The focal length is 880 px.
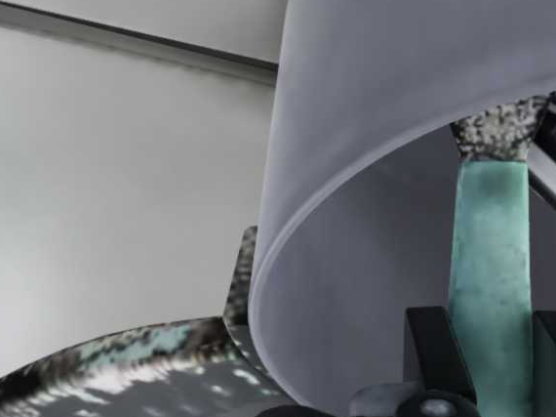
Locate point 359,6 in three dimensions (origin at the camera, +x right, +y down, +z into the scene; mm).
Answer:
(14, -34, 148)

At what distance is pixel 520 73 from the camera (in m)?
0.114

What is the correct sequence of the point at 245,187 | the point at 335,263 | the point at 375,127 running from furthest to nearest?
the point at 245,187
the point at 335,263
the point at 375,127

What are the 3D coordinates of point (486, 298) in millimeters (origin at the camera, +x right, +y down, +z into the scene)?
(39, 17, 161)

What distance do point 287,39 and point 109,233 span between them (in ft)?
0.388

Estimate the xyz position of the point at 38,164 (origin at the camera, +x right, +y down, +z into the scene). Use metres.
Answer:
(-0.068, -0.013, 0.253)

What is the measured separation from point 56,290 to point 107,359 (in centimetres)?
11.4

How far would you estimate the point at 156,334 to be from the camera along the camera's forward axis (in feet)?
0.628

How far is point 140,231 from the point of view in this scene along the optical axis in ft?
0.899

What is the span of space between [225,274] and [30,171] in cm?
7.1

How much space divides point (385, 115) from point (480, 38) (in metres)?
0.017

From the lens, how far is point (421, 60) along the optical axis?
12.6cm

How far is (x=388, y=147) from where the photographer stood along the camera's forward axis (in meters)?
0.121

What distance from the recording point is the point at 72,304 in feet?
1.004

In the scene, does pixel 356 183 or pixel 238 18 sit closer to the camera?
pixel 238 18

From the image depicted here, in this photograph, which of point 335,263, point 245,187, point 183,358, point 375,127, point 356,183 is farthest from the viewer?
point 245,187

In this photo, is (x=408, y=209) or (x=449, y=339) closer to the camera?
(x=449, y=339)

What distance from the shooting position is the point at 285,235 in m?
0.137

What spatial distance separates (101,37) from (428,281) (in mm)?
103

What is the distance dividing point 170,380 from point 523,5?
0.365 feet

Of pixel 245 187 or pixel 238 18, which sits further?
pixel 245 187

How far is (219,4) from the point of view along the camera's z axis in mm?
207

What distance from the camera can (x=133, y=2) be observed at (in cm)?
20.8
